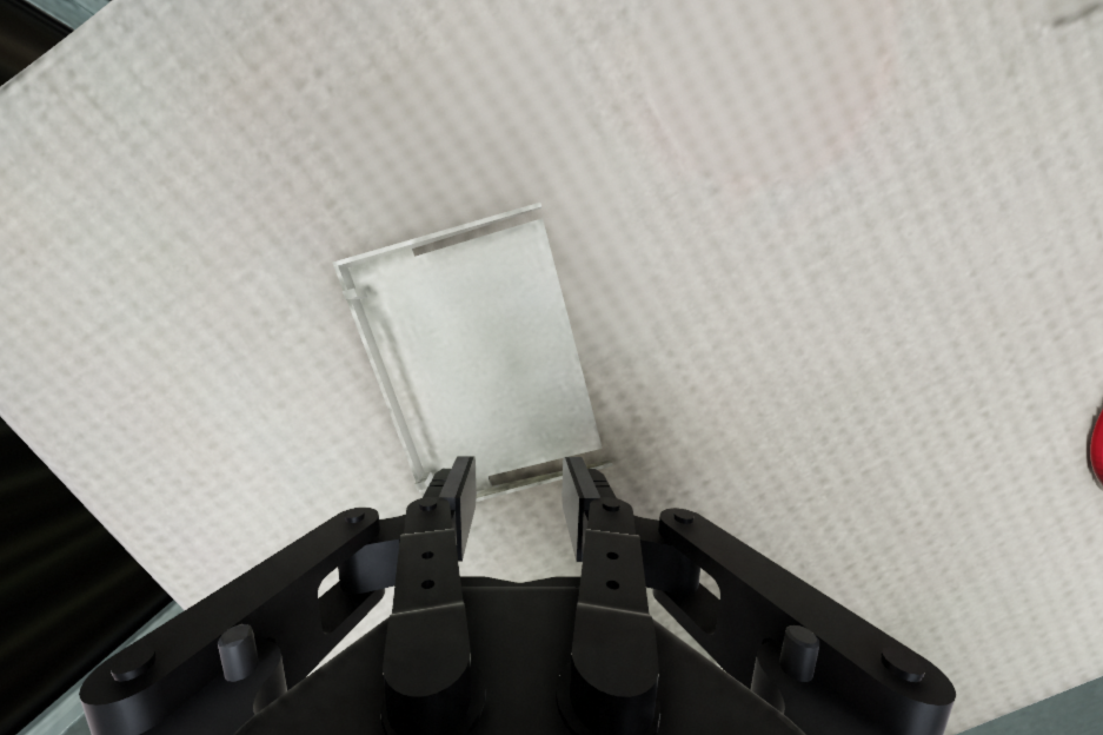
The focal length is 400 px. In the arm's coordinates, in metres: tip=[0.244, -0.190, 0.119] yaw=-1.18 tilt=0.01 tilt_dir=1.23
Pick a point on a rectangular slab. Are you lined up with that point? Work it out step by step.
Rectangular slab: at (486, 324)
Going straight down, the gripper lands at: (519, 430)
Gap right in the picture ≈ -0.018 m
Gap up in the picture ≈ 0.057 m
Picture right, in the arm's axes = (cos(yaw), sin(yaw)) = (cos(-1.18), sin(-1.18)) = (0.381, -0.925)
Picture up, in the arm's axes = (-sin(yaw), cos(yaw)) = (0.925, 0.381)
Move = gap right * picture right + gap up * picture up = -0.018 * (0.381, -0.925) + 0.057 * (0.925, 0.381) = (0.046, 0.038) m
Target = tip + move = (0.244, -0.190) + (0.046, 0.038) = (0.290, -0.152) m
Distance to move = sqrt(0.046^2 + 0.038^2) = 0.060 m
Lined up (within 0.02 m)? 0.060 >= 0.02, so no
